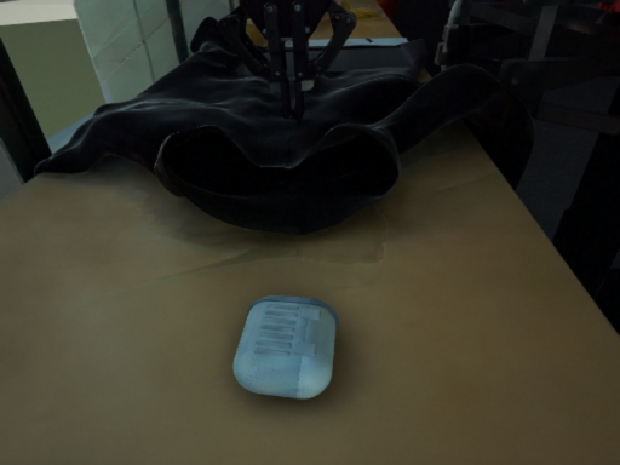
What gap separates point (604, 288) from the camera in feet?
3.064

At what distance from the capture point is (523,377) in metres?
0.188

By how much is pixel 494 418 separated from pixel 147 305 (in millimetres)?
196

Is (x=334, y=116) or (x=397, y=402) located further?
(x=334, y=116)

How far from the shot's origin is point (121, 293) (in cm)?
24.7

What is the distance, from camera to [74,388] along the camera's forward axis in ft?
0.630

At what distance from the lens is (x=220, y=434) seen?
0.559 feet

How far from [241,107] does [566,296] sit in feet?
1.217

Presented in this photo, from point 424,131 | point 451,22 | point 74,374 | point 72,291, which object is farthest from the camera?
point 451,22

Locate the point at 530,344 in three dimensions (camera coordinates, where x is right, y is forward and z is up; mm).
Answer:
(116, 203, -59)

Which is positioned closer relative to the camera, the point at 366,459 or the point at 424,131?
the point at 366,459

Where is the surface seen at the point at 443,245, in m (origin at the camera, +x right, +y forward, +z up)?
(0.095, 0.275, -0.009)

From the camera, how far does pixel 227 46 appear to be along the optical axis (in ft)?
2.337

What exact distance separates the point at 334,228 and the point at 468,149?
20.2 cm

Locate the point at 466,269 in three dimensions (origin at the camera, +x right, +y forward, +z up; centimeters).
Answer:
(10.2, 25.3, -2.4)

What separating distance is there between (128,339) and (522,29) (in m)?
0.489

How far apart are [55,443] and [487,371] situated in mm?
201

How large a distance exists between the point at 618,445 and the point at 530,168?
2.005m

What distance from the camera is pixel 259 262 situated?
10.53 inches

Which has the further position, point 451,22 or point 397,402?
point 451,22

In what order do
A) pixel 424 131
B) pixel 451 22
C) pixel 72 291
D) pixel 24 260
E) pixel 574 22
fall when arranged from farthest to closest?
1. pixel 451 22
2. pixel 574 22
3. pixel 424 131
4. pixel 24 260
5. pixel 72 291

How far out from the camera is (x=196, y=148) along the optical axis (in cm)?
37.0

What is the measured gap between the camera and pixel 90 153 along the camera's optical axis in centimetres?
35.9
